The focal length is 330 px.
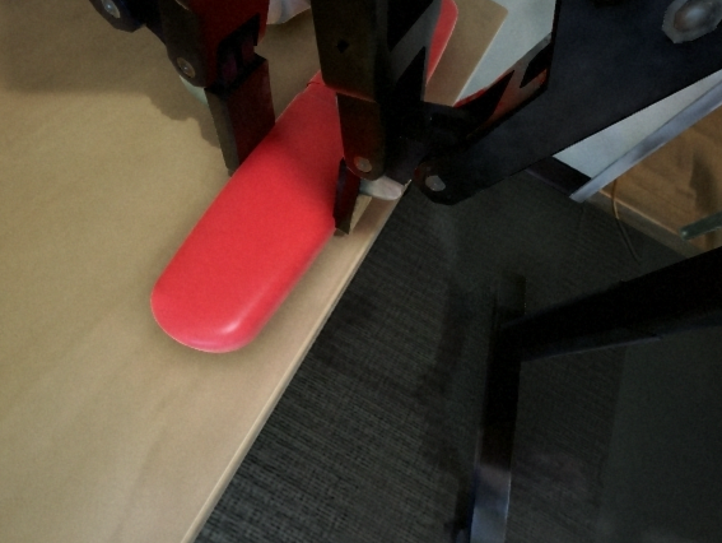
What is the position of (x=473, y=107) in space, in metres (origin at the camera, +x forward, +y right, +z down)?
(0.081, 0.028, -0.041)

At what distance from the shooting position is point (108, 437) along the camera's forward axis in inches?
4.08

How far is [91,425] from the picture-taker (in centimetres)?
10.4

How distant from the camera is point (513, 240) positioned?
3.516ft

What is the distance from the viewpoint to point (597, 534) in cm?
81.3

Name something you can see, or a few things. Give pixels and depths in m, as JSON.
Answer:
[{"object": "red case", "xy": [243, 244], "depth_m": 0.108}]

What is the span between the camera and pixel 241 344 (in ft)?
0.352

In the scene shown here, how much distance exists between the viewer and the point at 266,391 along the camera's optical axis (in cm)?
11.4

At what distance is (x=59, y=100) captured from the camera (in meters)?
0.139

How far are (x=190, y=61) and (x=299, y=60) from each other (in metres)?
0.099

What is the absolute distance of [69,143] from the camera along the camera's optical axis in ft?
0.437

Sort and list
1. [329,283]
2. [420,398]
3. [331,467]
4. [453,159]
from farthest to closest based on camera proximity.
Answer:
[420,398], [331,467], [329,283], [453,159]

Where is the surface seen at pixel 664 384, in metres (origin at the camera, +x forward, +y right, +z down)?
(0.975, 0.927, 0.343)

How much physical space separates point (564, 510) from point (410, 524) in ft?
1.309

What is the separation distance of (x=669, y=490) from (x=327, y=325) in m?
1.023

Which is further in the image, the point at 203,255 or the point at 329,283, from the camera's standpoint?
the point at 329,283

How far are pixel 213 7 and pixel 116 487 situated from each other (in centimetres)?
12.7

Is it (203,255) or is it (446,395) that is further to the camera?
(446,395)
